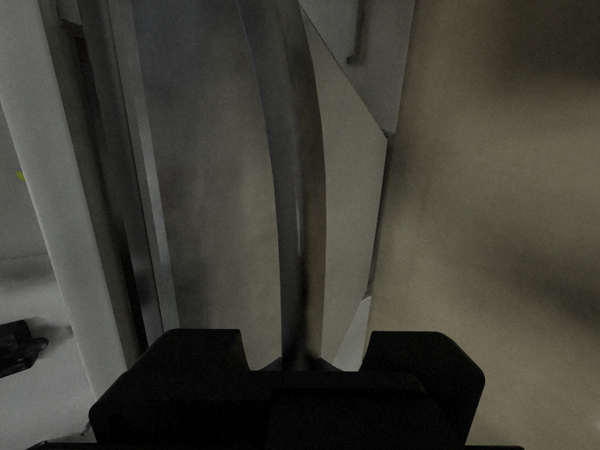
**For this image, determine the depth of the spot at pixel column 126, row 90.
a) 7 inches b) 3 inches**
b

**Could you estimate how far the spot at pixel column 3, row 398 is from the camera?
a) 42 inches b) 25 inches**
b

**camera-to-spot at pixel column 48, row 34 minus camera-to-spot at pixel column 242, row 66?
a) 4 inches b) 6 inches c) 9 inches d) 3 inches**
d

**Estimate the camera's range to the spot at pixel column 412, row 158.
a) 14 inches b) 27 inches**
b

